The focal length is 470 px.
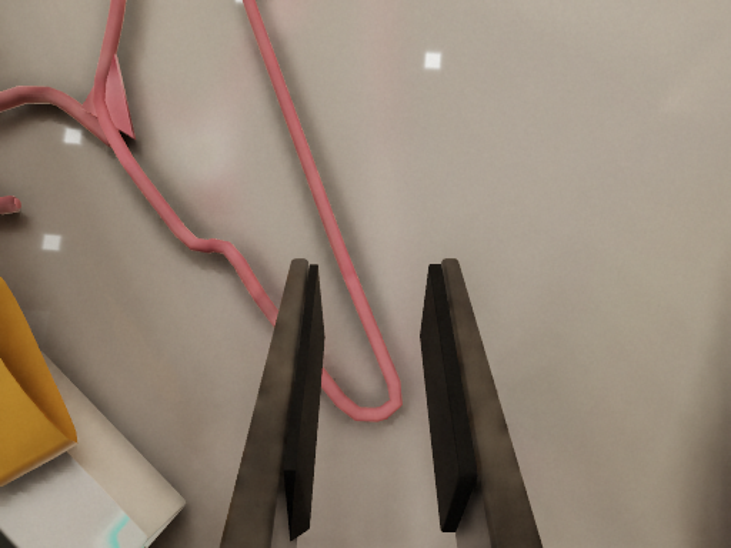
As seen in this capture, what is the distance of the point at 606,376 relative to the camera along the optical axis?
169mm

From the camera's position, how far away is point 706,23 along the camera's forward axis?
18.6 cm

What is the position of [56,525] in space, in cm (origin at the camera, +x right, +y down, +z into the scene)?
(-9.0, 7.3, 13.5)

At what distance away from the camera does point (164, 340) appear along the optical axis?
171mm

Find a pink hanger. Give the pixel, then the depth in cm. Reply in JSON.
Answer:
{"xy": [107, 122], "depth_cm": 17.2}

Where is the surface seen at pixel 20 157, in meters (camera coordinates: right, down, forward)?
(-0.134, -0.045, 0.181)

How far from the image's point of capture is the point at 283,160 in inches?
7.09

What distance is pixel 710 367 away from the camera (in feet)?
0.56

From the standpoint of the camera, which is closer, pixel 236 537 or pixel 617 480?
pixel 236 537

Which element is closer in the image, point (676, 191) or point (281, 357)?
point (281, 357)

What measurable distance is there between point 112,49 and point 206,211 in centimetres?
7.1

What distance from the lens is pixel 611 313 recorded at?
172 millimetres

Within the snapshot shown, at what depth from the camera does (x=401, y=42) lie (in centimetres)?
18.6

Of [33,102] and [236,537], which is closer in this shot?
[236,537]

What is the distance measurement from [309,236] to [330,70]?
0.07m

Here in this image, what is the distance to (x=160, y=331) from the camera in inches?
6.76

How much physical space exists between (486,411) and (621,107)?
155 mm
